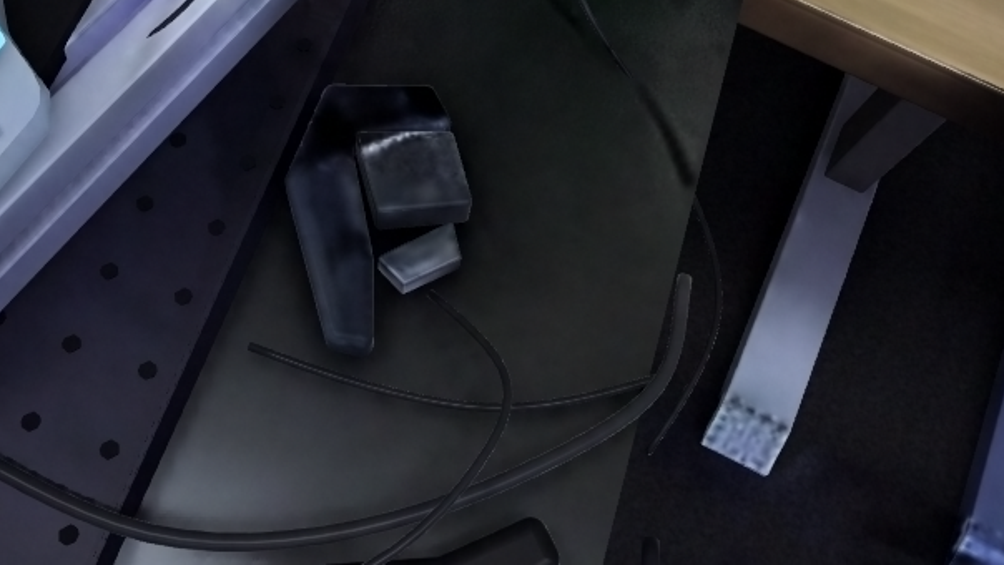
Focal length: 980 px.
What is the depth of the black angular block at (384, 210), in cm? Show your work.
Actual span ≈ 5.9 cm
Edges: (297, 233), (468, 188)
Span in pixels = √((468 - 297)² + (233 - 188)²) = 177 px
Distance from the camera = focal length · actual span / span in pixels = 980 · 5.9 / 177 = 32.7 cm
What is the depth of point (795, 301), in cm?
108.0
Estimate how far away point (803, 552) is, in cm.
101.6
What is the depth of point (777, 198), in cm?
117.6
